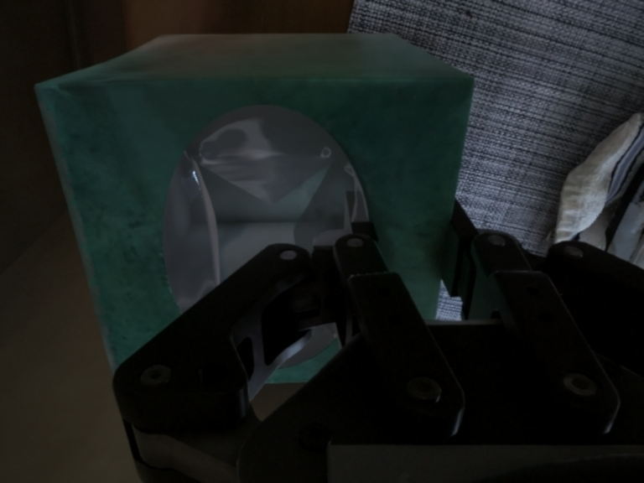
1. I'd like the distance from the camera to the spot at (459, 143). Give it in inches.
5.2 inches
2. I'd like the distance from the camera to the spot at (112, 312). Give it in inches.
6.1 inches
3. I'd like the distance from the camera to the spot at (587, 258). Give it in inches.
4.7 inches
